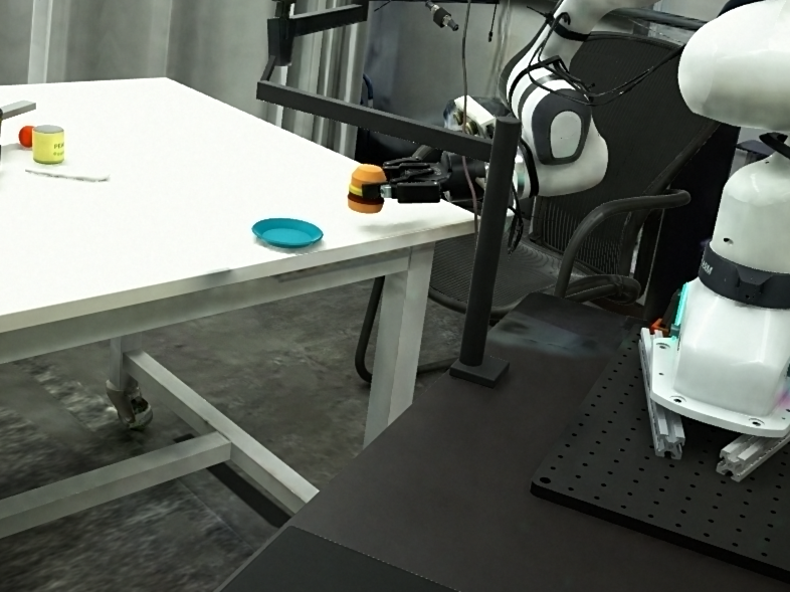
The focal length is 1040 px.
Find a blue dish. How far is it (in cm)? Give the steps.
Position in the image: (272, 232)
Edge pixels: (253, 232), (323, 232)
Apparent size = 323 - 253 = 70 px
Real size ≈ 9.5 cm
Depth = focal length × real size / apparent size = 1040 × 9.5 / 70 = 141.1 cm
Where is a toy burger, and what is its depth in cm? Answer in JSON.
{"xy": [358, 202], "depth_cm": 144.5}
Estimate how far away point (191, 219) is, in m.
1.427
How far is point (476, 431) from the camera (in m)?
1.085
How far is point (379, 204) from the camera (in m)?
1.454
